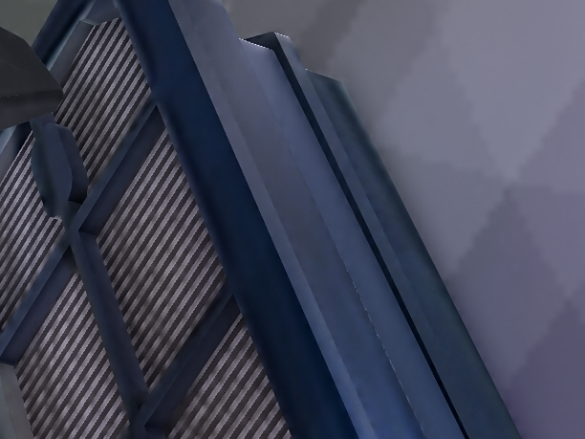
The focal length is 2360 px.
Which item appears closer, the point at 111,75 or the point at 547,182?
the point at 547,182

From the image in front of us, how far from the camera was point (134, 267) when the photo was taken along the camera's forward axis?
0.411m

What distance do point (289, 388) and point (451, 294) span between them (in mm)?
71

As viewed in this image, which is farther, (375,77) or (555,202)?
(375,77)

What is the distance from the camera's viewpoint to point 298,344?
354mm

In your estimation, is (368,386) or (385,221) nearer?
(368,386)

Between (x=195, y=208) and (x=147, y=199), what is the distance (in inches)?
0.70

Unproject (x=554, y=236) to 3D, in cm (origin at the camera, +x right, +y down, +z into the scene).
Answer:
(4.4, 0.3, 39.7)

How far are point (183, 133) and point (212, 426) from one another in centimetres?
5.4

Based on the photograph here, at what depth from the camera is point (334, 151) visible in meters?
0.428

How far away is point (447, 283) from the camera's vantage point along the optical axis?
0.419 meters

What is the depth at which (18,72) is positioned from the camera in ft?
1.168

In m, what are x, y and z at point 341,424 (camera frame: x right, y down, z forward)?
(0.007, 0.029, 0.340)

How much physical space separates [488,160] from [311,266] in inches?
2.14

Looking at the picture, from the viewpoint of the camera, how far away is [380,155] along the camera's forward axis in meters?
0.448

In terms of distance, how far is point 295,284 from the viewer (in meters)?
0.361

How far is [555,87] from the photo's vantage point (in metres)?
0.408

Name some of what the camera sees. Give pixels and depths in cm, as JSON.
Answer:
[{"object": "blue filter", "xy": [468, 397], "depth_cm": 39.2}]
